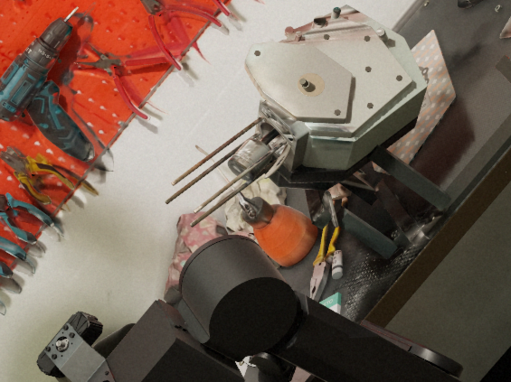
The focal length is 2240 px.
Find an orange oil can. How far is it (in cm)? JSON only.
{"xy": [289, 244], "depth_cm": 363.0}
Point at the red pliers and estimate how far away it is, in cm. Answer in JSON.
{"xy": [99, 64], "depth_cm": 364.8}
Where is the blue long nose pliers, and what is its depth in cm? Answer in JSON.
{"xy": [22, 204], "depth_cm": 370.9}
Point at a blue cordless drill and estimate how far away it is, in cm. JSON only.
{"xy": [43, 95], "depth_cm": 361.0}
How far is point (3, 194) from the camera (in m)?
3.70
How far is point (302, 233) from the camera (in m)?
3.63
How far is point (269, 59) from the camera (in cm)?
325.9
